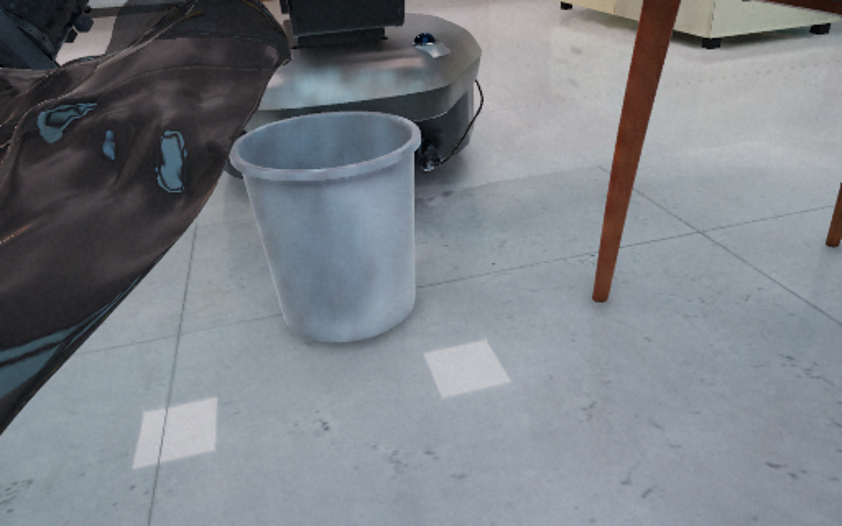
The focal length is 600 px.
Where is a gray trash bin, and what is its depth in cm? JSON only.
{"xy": [316, 178], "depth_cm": 62.6}
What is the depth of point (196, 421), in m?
0.656
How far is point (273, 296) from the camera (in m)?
0.870
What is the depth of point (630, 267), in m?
0.874
